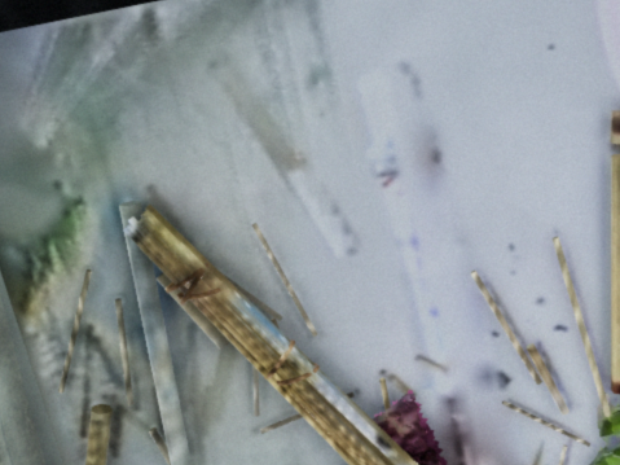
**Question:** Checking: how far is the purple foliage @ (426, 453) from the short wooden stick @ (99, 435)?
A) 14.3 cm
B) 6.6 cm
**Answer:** A)

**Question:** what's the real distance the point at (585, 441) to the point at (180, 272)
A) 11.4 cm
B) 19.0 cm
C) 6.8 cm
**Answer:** B)

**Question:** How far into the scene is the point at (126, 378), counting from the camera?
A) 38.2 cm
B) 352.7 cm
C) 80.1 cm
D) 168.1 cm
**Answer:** A)

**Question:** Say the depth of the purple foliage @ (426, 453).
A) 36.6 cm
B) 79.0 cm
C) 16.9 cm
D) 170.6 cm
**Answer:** A)

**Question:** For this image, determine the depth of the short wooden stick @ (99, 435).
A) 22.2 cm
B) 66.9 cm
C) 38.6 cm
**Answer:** C)

